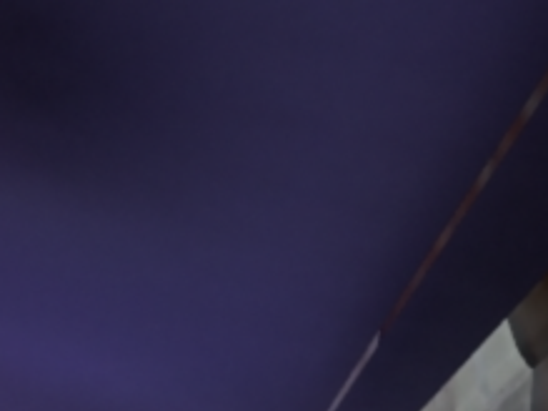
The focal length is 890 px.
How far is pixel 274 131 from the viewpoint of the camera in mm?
224

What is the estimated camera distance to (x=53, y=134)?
9.54 inches

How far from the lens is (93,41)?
20.7 cm

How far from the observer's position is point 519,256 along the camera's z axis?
251 mm

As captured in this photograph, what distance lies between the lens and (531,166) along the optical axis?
0.717 ft

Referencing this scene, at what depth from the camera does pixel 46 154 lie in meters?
0.252

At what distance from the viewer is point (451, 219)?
0.241m

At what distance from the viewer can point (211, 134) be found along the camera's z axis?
22.9 cm

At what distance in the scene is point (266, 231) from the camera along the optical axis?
0.264 metres

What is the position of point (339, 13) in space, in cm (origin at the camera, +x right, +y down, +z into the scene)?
(1.3, -3.9, 18.8)
